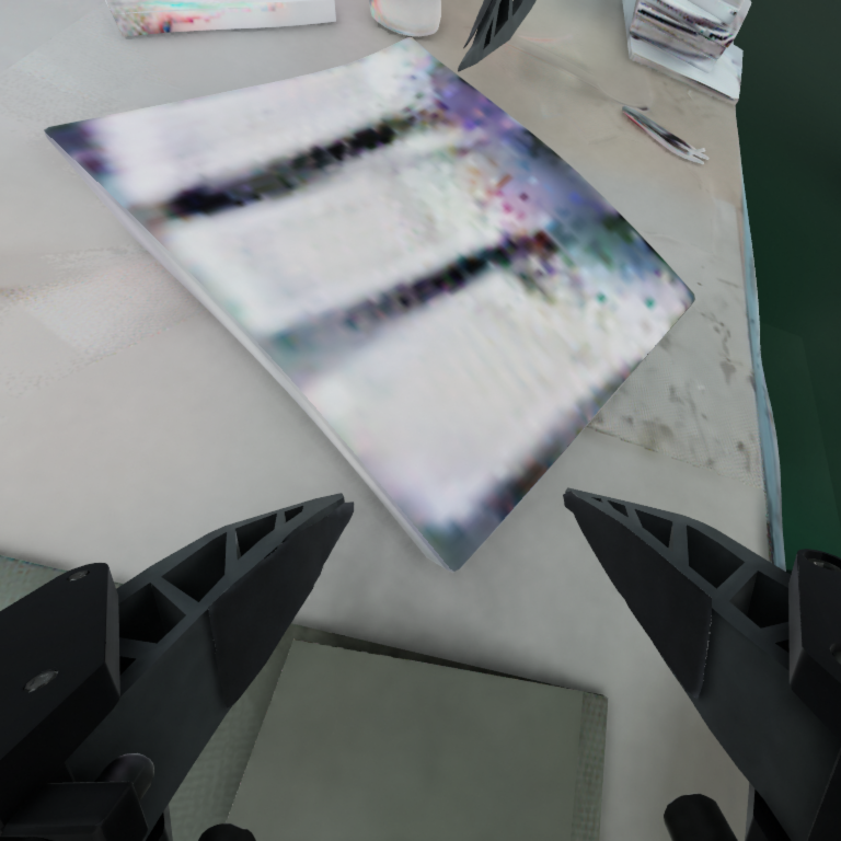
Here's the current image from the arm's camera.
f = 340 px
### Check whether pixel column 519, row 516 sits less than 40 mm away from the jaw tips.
no

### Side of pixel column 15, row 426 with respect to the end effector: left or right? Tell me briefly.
Hmm, left.

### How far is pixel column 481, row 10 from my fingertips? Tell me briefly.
330 mm in a straight line.

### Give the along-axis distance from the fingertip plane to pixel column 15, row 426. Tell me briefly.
Something like 48 mm.

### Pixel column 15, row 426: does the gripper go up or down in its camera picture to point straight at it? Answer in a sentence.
Go up.

